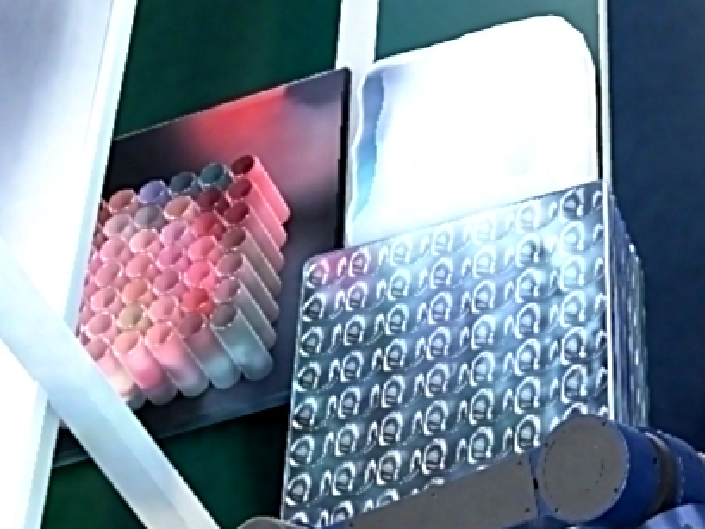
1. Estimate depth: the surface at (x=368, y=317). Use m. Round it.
roughly 2.7 meters
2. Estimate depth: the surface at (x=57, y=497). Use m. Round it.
roughly 2.9 meters
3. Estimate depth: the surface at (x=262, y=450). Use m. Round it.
roughly 2.8 meters
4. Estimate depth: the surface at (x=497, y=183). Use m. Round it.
roughly 2.7 meters
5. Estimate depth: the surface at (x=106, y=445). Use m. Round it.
roughly 2.2 meters
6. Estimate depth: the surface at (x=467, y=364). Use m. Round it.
roughly 2.5 meters
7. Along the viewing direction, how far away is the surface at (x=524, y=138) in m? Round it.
roughly 2.8 meters
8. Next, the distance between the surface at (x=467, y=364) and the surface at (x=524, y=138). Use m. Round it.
roughly 0.3 meters
